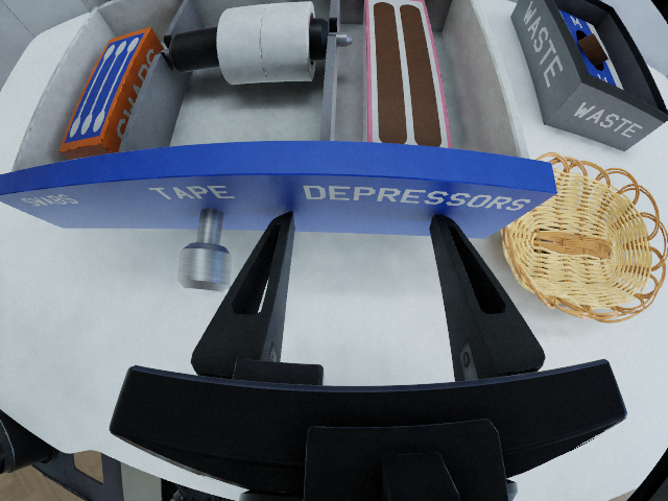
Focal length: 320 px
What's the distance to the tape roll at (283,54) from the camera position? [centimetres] Around 13.0 cm.
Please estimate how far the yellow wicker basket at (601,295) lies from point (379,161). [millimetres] 221 mm or so.
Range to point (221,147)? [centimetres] It's about 9.5 cm away.
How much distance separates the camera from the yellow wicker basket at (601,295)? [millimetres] Close to 185 mm.
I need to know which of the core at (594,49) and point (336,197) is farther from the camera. The core at (594,49), it's more distant.
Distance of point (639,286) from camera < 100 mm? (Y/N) N
